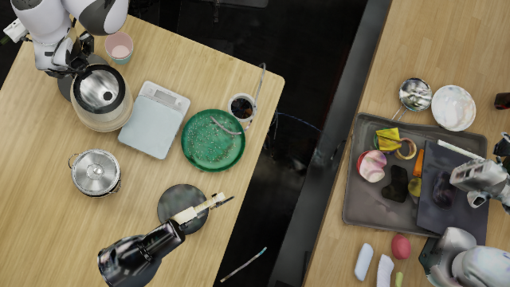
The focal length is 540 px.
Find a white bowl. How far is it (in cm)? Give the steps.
Location: (449, 104)
Edges: (453, 85), (453, 130)
Apparent size = 130 - 85 = 45 px
True size ≈ 15.5 cm
Distance from the camera = focal length * true size / apparent size = 540 * 15.5 / 45 = 186.0 cm
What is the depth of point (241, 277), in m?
2.296
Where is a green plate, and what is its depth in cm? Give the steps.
Location: (212, 149)
Edges: (181, 140), (245, 140)
Apparent size = 245 - 181 = 64 px
True size ≈ 19.1 cm
Distance from the camera = focal length * true size / apparent size = 540 * 19.1 / 64 = 161.2 cm
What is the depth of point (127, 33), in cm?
162.6
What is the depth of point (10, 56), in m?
2.276
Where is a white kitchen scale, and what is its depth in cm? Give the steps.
Location: (151, 107)
Edges: (140, 151), (168, 89)
Apparent size = sqrt((168 - 140)^2 + (151 - 89)^2) = 68 px
True size ≈ 20.3 cm
Distance from the camera = focal length * true size / apparent size = 540 * 20.3 / 68 = 161.2 cm
